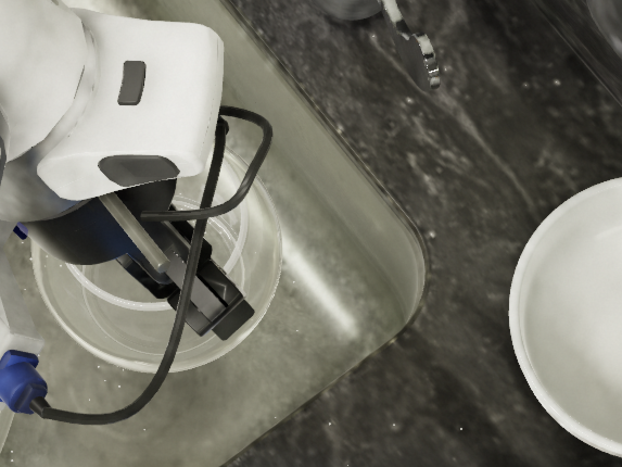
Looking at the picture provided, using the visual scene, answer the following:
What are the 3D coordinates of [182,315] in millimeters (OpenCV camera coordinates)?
(-54, 35, 1188)

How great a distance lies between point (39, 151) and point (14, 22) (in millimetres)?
65

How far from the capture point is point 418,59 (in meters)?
1.295

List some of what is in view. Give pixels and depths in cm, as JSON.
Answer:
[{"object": "faucet handle", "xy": [423, 61], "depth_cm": 128.4}]

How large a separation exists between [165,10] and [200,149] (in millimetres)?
381

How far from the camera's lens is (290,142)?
4.846ft

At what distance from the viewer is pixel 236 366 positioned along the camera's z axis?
1.498 meters

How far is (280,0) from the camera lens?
1407mm

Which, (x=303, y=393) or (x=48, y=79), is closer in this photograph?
(x=48, y=79)

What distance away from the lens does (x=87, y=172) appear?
45.96 inches

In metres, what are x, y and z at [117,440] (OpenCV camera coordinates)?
(-0.102, 0.109, 1.485)

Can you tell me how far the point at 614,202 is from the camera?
1336mm

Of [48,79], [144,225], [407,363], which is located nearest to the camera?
[48,79]

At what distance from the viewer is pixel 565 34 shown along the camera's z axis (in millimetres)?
1397

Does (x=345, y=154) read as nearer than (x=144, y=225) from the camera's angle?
No

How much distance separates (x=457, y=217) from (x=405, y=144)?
45 millimetres

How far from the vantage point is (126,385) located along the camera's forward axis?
1495 millimetres

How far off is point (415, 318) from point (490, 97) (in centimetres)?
12.1
